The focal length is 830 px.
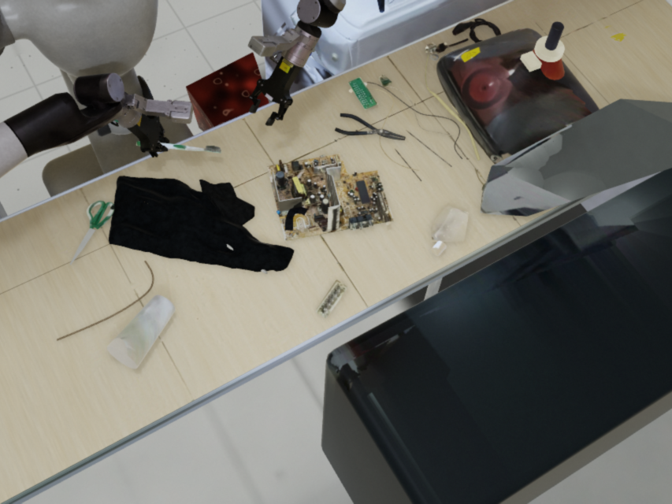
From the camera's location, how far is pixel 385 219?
1.862 metres

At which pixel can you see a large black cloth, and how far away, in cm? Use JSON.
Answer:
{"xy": [190, 211], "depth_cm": 185.2}

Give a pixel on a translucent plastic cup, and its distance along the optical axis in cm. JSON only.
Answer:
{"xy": [141, 335], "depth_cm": 168.1}

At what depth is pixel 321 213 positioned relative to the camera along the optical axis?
6.236 feet

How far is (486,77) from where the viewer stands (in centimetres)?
195.4

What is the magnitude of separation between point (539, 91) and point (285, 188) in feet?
2.093

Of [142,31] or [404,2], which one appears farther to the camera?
[404,2]

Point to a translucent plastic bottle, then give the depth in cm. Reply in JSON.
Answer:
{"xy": [442, 228], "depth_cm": 187.5}

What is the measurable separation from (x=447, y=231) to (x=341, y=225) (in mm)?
243

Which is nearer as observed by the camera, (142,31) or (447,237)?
(142,31)

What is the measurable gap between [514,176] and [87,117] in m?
0.923

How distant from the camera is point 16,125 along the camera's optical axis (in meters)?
1.574

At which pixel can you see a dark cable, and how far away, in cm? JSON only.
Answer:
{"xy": [465, 26], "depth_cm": 216.8}

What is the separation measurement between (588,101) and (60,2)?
120.1 cm

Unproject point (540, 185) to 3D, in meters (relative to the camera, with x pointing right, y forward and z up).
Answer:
(0.470, 1.879, 0.153)

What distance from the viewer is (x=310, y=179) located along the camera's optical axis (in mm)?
1944

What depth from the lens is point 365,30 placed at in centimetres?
227.4

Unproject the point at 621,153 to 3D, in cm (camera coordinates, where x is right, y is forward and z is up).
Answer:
(66.7, 190.4, 23.1)

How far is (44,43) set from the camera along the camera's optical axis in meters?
1.656

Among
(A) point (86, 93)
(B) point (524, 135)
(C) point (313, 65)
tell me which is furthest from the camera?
(C) point (313, 65)

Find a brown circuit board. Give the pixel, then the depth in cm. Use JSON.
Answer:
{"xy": [349, 209], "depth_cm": 190.8}

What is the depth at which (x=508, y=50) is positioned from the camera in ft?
6.529
